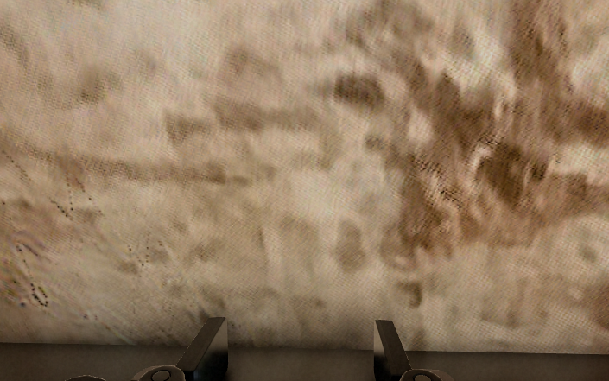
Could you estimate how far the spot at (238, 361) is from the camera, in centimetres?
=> 15.7 centimetres
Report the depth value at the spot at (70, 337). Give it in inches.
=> 6.7 inches
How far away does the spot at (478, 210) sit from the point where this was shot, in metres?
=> 0.146 metres
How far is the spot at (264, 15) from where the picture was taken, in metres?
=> 0.133 metres
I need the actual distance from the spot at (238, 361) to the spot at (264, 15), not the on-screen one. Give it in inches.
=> 5.3 inches
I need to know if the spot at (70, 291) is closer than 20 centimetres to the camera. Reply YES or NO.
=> YES
